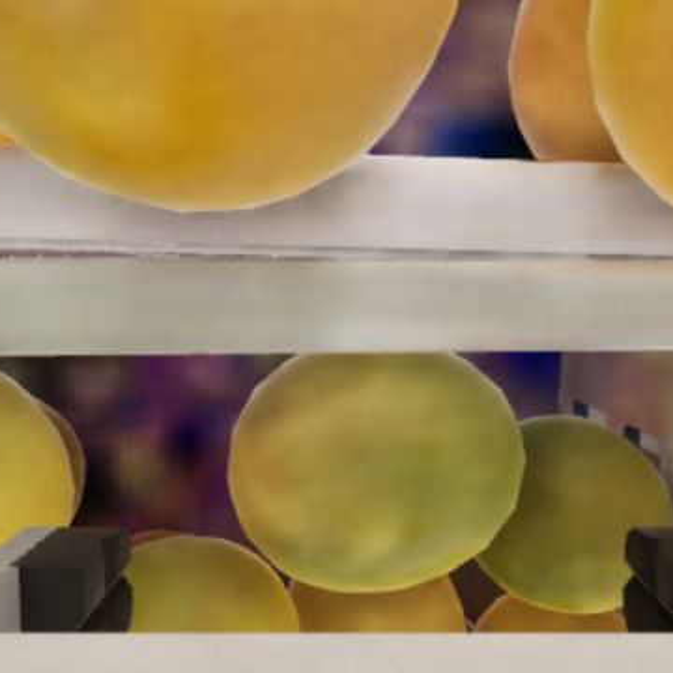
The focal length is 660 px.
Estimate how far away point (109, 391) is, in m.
0.236
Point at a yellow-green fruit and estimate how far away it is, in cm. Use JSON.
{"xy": [316, 481], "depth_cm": 12.7}
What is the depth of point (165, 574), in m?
0.151
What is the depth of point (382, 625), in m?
0.180
